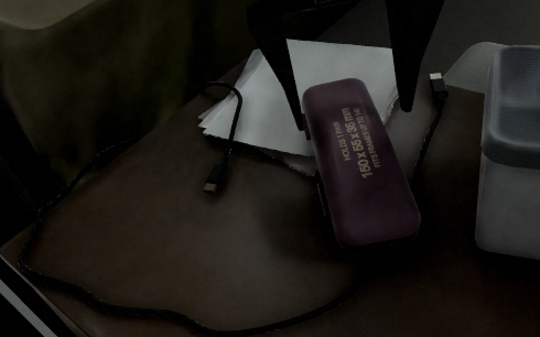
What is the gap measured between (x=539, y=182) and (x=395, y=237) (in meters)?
0.075

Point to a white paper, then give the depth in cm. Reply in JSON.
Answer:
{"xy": [252, 62], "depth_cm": 46.3}

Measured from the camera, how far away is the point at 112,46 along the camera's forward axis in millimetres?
476

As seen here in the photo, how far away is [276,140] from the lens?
1.192ft

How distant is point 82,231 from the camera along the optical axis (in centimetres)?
33.7

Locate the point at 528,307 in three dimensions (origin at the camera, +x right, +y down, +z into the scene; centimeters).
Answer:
(13.2, 7.1, 24.5)

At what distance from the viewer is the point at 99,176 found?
0.380 m

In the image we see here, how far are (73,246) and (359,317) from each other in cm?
20.1

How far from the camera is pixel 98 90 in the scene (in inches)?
18.82

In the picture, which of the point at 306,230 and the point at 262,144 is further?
the point at 262,144

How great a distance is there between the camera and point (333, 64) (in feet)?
1.371

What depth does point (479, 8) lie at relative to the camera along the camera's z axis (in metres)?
1.362

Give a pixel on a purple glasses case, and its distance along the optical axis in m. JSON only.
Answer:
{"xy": [379, 200], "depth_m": 0.267}

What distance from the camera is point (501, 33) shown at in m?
1.249

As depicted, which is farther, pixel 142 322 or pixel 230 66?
pixel 230 66

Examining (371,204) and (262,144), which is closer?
(371,204)

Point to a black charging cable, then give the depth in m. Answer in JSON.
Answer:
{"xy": [60, 197], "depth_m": 0.365}

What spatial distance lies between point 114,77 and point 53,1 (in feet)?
0.292

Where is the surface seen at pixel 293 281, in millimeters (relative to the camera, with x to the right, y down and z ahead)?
(14, 66, 279)

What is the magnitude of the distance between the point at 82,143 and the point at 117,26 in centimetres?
12.1
